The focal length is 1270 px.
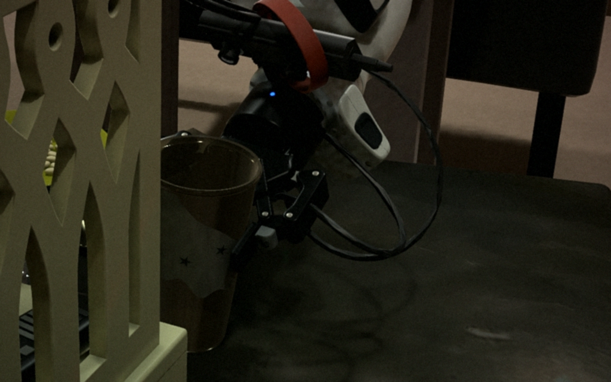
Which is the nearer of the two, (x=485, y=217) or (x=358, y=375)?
(x=358, y=375)

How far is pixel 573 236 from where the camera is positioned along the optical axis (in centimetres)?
123.6

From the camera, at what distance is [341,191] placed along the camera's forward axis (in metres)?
1.293

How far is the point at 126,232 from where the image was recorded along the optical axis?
2.557 ft

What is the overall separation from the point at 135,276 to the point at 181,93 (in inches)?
73.74

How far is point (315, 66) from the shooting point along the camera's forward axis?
3.240ft

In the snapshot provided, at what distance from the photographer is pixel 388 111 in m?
1.534

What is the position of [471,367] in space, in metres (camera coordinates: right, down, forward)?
(0.134, 0.142, 1.025)

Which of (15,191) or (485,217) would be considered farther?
(485,217)

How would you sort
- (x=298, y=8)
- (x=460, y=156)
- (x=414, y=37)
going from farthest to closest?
1. (x=460, y=156)
2. (x=414, y=37)
3. (x=298, y=8)

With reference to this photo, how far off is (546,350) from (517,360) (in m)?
0.032

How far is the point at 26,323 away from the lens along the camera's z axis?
0.836m

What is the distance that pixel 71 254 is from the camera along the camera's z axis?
28.33 inches

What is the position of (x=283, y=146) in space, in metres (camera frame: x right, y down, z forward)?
(-0.018, -0.036, 1.040)

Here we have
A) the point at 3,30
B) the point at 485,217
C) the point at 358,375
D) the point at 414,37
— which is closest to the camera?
the point at 3,30

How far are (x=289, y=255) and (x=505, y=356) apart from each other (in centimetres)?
23.3

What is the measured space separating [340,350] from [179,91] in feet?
5.569

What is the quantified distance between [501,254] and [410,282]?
0.354 feet

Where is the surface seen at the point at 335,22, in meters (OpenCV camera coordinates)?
(0.025, -0.143, 1.083)

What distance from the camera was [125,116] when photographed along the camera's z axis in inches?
29.54

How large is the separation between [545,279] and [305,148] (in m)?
0.272

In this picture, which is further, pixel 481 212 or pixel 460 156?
pixel 460 156

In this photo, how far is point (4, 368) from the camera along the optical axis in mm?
678
